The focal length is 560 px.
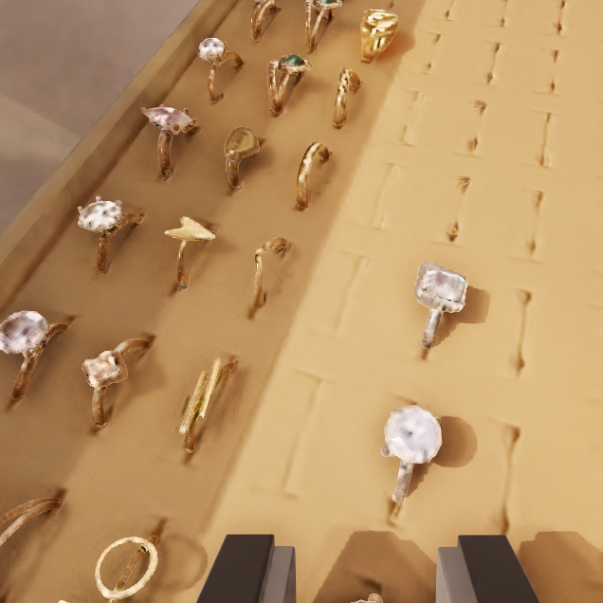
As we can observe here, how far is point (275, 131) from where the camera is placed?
0.540ft

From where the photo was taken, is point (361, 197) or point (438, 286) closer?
point (438, 286)

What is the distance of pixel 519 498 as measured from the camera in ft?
0.33

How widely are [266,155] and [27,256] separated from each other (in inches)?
2.60

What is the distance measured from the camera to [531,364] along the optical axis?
115mm

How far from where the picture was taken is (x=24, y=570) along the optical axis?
102 mm

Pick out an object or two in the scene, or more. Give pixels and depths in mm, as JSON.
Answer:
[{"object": "crossover ring", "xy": [39, 506], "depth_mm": 102}, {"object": "gold solitaire ring", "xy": [24, 327], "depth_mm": 115}]

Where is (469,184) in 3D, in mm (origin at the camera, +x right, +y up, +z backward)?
(46, 32, -147)

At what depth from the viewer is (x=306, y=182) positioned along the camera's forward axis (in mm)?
144

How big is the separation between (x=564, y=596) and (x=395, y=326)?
0.06m

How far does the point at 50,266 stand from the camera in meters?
0.14

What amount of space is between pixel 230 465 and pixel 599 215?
0.11m

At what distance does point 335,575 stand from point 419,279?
2.31 inches

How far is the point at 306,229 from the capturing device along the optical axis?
142mm

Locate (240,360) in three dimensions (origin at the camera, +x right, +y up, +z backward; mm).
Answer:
(-13, -13, -121)

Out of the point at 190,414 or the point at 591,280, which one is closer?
the point at 190,414

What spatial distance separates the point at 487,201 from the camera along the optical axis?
0.14 metres

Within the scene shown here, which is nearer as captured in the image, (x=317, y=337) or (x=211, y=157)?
(x=317, y=337)
